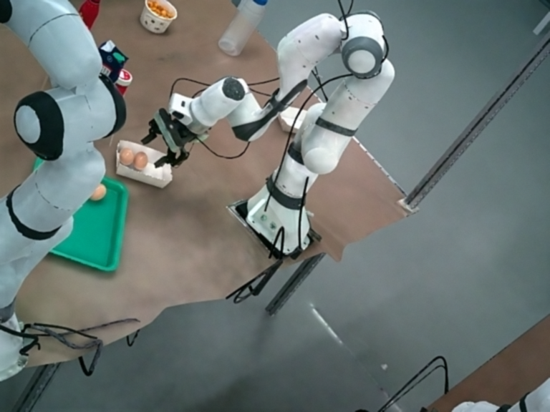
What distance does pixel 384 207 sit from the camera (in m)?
3.306

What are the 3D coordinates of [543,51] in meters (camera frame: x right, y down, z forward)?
(0.805, -0.462, 2.916)

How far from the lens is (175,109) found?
8.557 ft

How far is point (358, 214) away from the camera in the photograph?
3202 millimetres

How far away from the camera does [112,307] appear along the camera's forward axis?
242.3cm

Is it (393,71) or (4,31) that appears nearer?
(393,71)

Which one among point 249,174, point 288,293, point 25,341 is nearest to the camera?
point 25,341

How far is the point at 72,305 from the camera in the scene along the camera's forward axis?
7.760 ft

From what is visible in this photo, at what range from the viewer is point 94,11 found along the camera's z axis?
9.016ft

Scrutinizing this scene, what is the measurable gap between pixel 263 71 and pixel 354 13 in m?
0.971

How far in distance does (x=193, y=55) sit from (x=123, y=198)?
0.854 metres

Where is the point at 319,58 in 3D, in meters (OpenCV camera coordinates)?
(0.115, -0.385, 2.534)

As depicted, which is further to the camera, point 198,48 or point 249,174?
point 198,48

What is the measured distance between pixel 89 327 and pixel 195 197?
647 millimetres

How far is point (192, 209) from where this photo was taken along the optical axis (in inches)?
110.88

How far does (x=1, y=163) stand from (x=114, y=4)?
966mm

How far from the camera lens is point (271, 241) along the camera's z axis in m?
2.857
